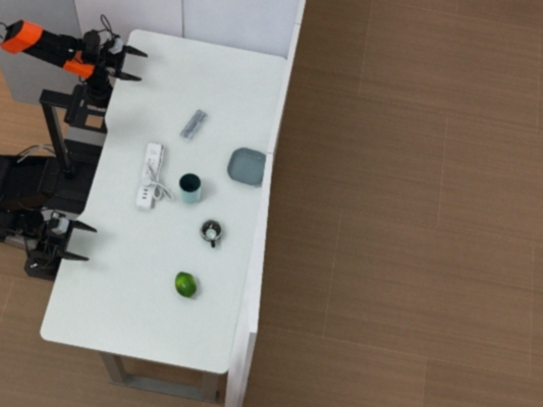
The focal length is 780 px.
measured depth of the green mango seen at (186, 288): 2.4 m.
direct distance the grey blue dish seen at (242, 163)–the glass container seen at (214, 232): 0.3 m.
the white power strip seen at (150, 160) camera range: 2.7 m.
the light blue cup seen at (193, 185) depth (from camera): 2.6 m.
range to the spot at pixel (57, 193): 2.7 m.
